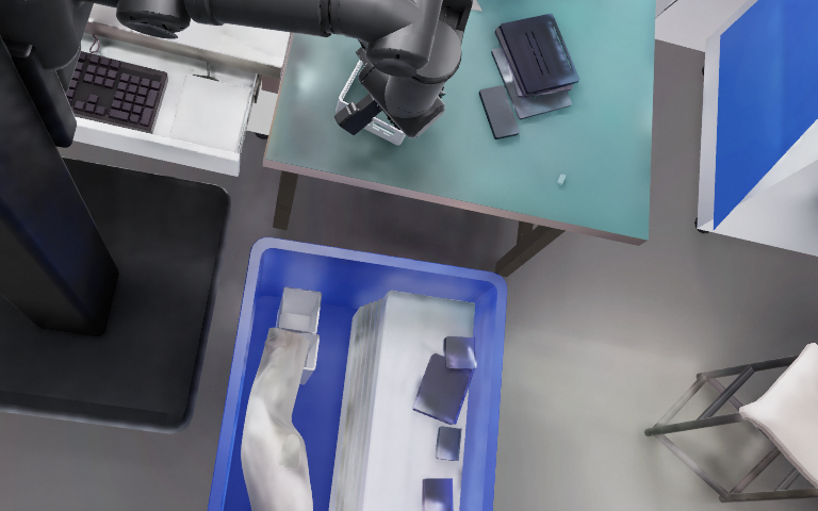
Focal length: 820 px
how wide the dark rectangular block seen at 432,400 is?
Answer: 0.09 m
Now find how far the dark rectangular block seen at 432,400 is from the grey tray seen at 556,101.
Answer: 0.64 m
